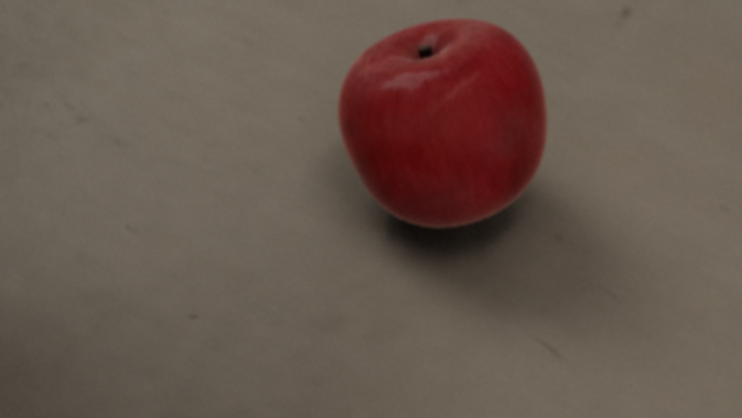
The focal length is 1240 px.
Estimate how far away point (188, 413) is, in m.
0.417
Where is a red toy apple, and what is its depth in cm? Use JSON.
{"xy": [443, 146], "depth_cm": 44.0}
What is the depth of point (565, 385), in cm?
44.7
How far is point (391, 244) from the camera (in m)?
0.485
